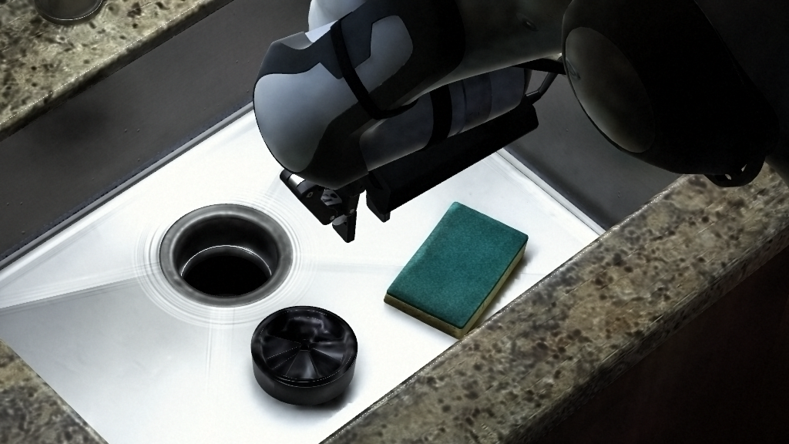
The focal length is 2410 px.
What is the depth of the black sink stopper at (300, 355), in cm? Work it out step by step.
True size: about 8.5 cm
Edges: (252, 355), (356, 355)
Size in the image = 356 - 252 = 104 px
Distance = focal length * true size / size in the image = 2410 * 8.5 / 104 = 197.0 cm
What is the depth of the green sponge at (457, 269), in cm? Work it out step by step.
True size: about 7.8 cm
Edges: (421, 244), (494, 296)
Size in the image = sqrt((494 - 421)^2 + (296 - 244)^2) = 90 px
Distance = focal length * true size / size in the image = 2410 * 7.8 / 90 = 208.9 cm
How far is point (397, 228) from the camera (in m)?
2.084
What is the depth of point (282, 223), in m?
2.085
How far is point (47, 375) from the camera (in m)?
1.961
